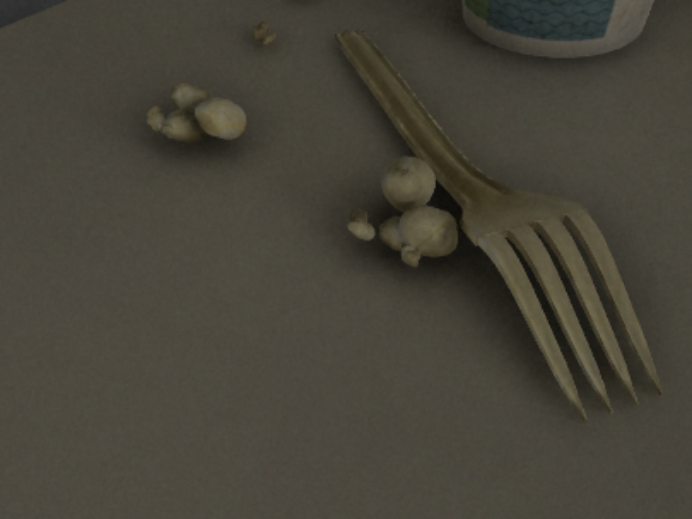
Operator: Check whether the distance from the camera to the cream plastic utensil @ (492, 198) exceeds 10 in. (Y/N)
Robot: N
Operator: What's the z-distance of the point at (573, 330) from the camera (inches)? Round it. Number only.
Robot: 5
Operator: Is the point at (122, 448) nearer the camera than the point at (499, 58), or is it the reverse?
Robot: point at (122, 448)
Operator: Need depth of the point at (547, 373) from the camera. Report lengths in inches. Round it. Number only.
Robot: 5
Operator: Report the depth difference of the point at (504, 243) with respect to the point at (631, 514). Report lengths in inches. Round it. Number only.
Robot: 1
